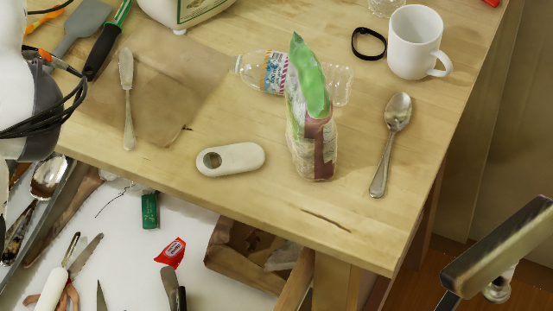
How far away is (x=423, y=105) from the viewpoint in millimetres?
2196

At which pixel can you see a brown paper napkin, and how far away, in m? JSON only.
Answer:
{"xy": [162, 76], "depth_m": 2.214}

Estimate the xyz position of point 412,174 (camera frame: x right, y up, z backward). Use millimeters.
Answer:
(203, -29, -2120)

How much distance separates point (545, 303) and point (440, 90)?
963 millimetres

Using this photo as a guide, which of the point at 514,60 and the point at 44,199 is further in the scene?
the point at 514,60

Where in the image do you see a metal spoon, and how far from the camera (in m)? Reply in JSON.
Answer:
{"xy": [395, 110], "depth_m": 2.184}

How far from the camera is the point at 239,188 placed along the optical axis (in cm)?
209.9

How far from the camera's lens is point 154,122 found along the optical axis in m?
2.161

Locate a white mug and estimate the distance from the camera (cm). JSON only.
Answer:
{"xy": [417, 28], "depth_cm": 222.3}

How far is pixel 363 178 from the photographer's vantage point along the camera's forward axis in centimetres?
211.4

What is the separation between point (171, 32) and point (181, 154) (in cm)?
23.8

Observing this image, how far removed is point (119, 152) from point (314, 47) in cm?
36.2

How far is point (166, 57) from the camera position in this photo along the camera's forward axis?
7.336ft

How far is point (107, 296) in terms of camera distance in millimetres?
2203

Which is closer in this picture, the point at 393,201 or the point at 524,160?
the point at 393,201

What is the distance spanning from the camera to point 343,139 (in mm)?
2156

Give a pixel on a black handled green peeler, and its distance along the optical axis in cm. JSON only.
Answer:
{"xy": [105, 41], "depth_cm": 223.1}

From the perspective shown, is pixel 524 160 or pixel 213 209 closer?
pixel 213 209

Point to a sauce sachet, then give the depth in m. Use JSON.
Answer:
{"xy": [174, 256], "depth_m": 2.247}

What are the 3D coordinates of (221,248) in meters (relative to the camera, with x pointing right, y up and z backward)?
(-0.084, -0.143, -2.180)

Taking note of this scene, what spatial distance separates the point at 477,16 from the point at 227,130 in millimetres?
465

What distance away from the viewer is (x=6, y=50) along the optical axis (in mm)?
1646

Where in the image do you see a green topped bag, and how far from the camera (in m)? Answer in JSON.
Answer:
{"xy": [304, 70], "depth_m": 1.988}
